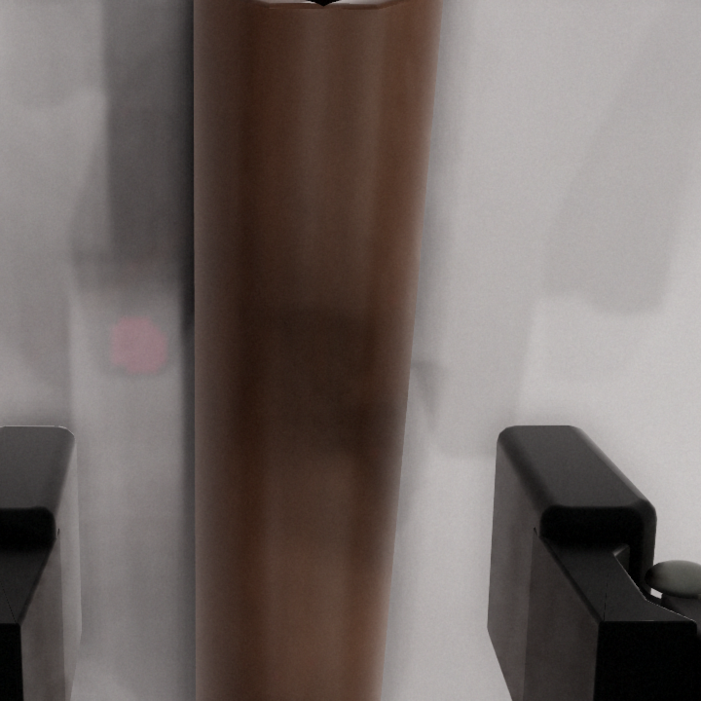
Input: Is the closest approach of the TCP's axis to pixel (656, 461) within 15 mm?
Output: No
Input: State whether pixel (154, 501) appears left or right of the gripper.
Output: Left
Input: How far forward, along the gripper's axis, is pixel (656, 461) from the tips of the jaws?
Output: 1.8 cm
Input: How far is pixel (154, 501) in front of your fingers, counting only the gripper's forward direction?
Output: 2.0 cm
